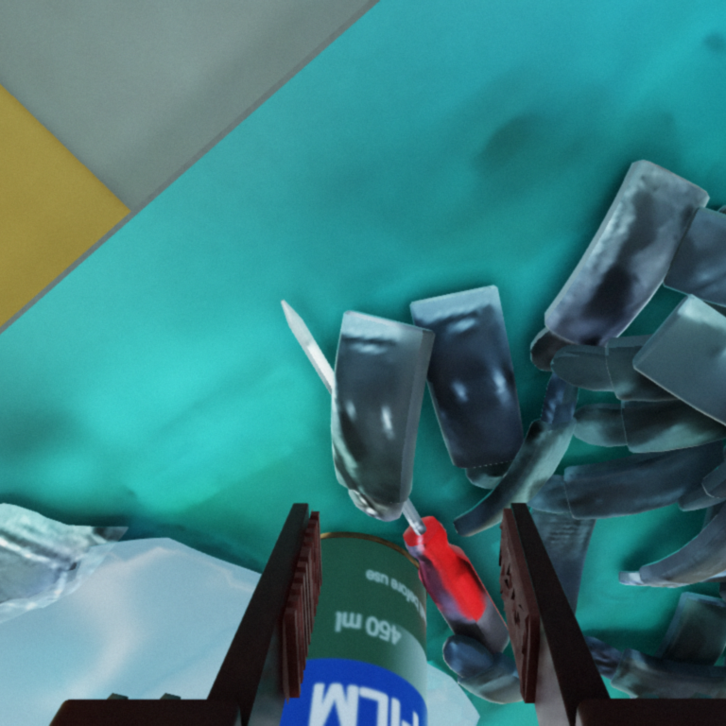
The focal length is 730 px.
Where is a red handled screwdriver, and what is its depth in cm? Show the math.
Location: (441, 567)
Endpoints: (427, 591), (472, 565)
Span in pixels = √((472 - 427)² + (591 - 565)²) = 52 px
Actual span ≈ 2.0 cm
Distance = focal length · actual span / span in pixels = 730 · 2.0 / 52 = 28.1 cm
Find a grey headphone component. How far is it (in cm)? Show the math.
Location: (360, 398)
Endpoints: (330, 410), (418, 423)
Span in pixels = √((418 - 330)² + (423 - 410)²) = 89 px
Actual span ≈ 3.0 cm
Distance = focal length · actual span / span in pixels = 730 · 3.0 / 89 = 24.6 cm
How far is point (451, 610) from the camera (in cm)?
28.9
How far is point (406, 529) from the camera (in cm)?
28.5
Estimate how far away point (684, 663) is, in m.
0.313
